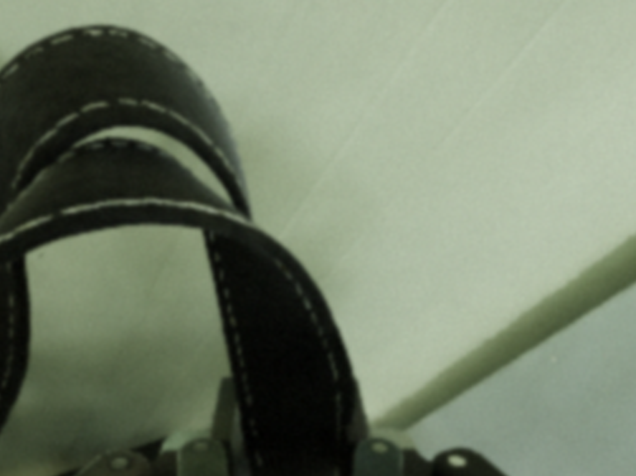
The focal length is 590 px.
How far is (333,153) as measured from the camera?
0.40 meters

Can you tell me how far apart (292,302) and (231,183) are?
0.087 ft

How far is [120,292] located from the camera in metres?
0.42

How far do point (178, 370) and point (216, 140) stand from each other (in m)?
0.51

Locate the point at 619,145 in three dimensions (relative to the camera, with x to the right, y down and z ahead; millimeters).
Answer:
(265, -77, 556)

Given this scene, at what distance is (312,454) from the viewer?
0.576 feet

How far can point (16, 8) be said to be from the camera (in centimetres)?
23.9

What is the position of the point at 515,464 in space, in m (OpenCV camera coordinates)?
(0.301, 0.348, 0.875)

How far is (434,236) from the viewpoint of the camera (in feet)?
1.83

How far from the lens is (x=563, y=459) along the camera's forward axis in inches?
32.19

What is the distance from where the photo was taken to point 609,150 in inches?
21.89

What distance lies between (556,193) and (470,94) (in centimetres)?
22.9

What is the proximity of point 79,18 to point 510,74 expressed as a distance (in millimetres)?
268

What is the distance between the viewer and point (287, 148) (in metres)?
0.37

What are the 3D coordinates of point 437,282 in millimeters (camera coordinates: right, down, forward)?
(130, 52, 656)

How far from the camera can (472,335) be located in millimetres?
897

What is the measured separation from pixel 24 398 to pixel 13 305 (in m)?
0.45
